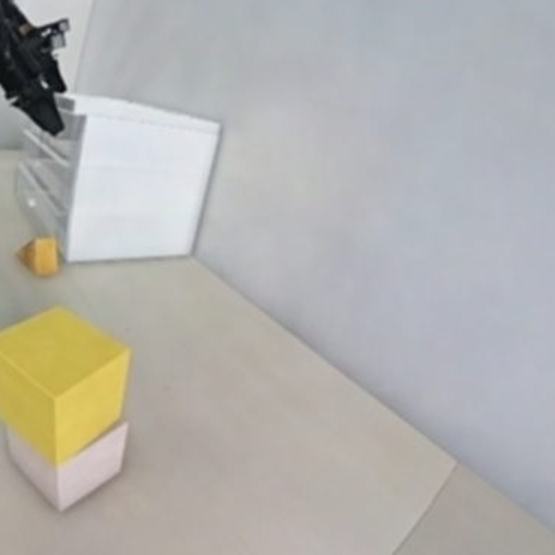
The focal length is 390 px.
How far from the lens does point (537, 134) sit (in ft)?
0.971

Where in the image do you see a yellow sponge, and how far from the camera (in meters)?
(47,252), 0.446 meters

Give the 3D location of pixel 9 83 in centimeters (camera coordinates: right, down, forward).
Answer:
(-34.5, -25.7, 37.2)

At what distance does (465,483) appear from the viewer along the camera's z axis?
1.125ft

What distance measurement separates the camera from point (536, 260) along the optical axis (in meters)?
0.315

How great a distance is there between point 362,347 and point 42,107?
0.524 meters

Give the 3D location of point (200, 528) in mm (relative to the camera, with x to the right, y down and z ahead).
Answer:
(-45, 180, 231)

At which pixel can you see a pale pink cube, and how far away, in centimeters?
(75, 470), 19.3 centimeters

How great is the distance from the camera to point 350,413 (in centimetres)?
40.8

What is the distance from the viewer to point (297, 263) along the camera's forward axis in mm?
513

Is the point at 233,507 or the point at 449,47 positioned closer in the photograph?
the point at 233,507

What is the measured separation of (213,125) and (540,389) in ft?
1.874

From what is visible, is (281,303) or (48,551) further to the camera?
(281,303)

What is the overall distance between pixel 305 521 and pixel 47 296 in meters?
0.379

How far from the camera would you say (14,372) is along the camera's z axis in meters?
0.158

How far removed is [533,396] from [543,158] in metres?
0.224

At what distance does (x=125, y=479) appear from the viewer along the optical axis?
245 millimetres

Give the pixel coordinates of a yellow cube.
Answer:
(30,387)

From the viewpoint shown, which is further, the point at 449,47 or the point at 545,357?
the point at 449,47

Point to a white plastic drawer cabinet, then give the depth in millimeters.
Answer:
(135,201), 539 millimeters

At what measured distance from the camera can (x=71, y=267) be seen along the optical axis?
491 millimetres
